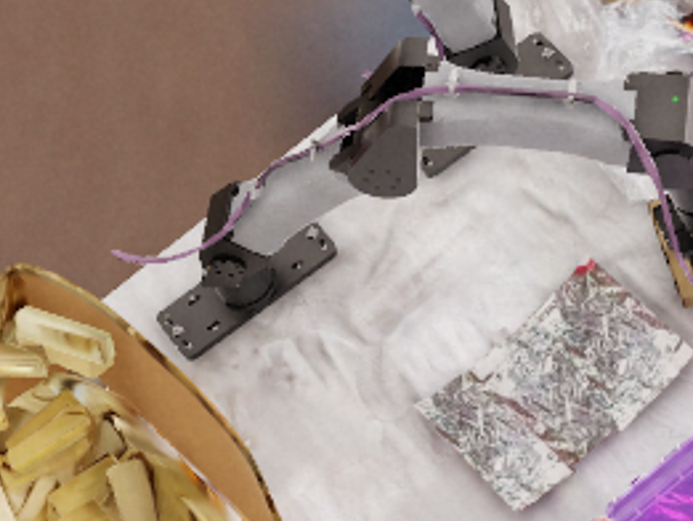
estimated depth of pixel column 359, row 354 (cm): 177
estimated depth of pixel column 564, row 248 (cm): 177
estimated depth of pixel column 78, row 179 (cm): 286
